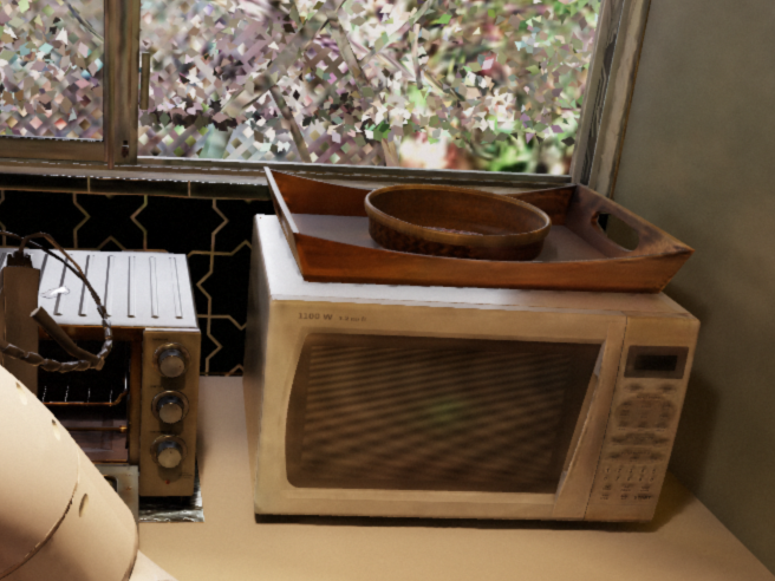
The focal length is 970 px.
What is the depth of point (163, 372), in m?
1.127
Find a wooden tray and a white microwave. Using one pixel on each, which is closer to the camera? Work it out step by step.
Wooden tray: pixel (580, 247), depth ≈ 140.1 cm
White microwave: pixel (546, 384), depth ≈ 117.0 cm
Depths: 117.0 < 140.1
Answer: white microwave
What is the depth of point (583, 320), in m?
1.145
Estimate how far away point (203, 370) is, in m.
1.636
